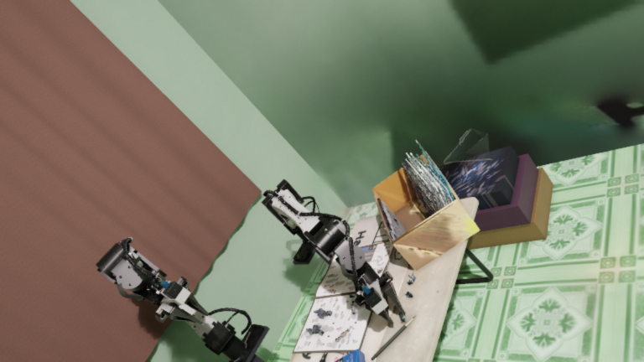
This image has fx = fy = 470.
larger camera distance the spot at pixel (543, 321) or the spot at pixel (261, 111): spot at pixel (261, 111)
larger camera distance the spot at pixel (356, 251) or the spot at pixel (417, 72): spot at pixel (417, 72)
larger camera distance the spot at pixel (299, 43) or the spot at pixel (244, 103): spot at pixel (244, 103)
the spot at pixel (212, 204) distance from viewpoint (m): 1.79
d(the spot at pixel (417, 72), the spot at pixel (543, 321)) (m): 0.85
d(the spot at pixel (212, 204), the spot at pixel (261, 111)) (m): 0.51
